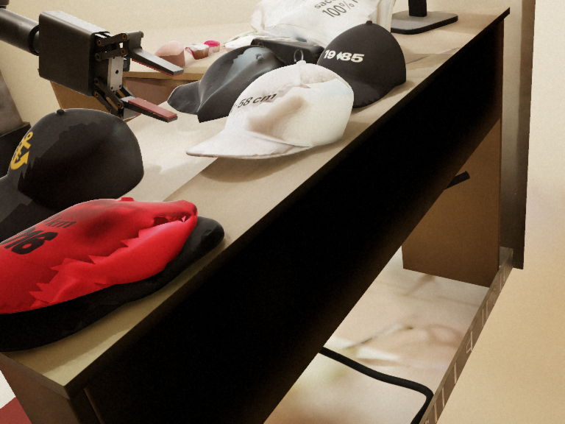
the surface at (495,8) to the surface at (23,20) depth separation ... 417 millimetres
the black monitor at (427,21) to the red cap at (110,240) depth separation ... 695 millimetres
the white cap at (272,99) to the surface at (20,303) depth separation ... 270 millimetres
